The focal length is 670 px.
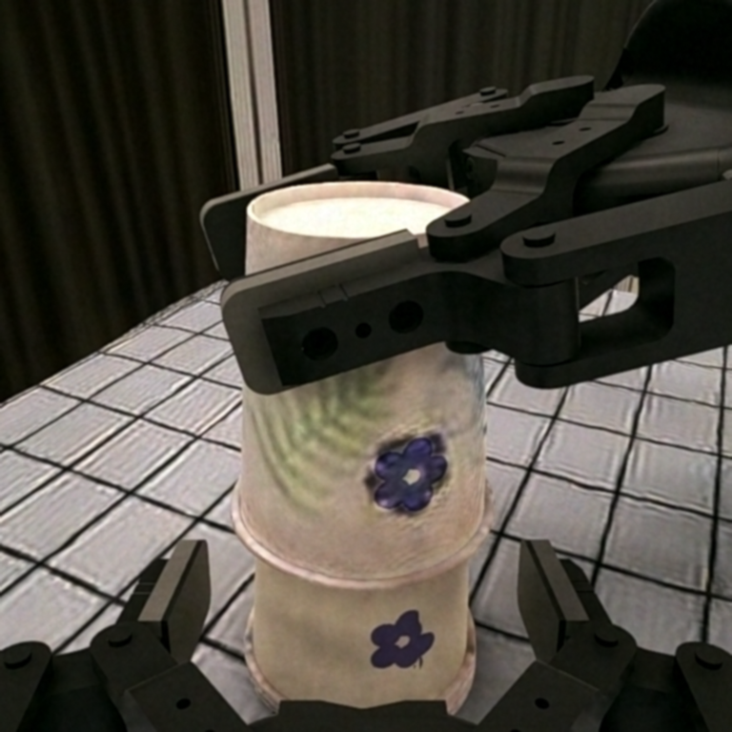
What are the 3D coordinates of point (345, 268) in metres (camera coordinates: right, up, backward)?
(-0.004, 0.017, -0.119)

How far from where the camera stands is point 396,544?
0.155 m

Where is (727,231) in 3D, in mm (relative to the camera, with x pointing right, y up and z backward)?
(55, 20, -101)

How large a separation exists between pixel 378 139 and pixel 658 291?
111mm

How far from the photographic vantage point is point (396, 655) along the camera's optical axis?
17.7cm

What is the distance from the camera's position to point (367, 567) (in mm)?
157

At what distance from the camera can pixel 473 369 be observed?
6.05 inches

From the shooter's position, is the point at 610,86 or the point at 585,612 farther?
the point at 610,86

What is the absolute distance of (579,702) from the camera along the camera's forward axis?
11.5 centimetres

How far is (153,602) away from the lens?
152 millimetres

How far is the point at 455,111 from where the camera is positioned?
176 mm

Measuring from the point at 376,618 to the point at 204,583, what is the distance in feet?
0.155

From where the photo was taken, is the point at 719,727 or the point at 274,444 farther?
the point at 274,444

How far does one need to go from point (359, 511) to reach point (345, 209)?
0.240 feet

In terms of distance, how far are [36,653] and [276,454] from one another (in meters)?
0.062

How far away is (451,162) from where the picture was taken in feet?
0.684

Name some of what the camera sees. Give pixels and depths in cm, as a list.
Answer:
- paper cup (442,598): 17.9 cm

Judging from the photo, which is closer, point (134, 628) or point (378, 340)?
point (378, 340)
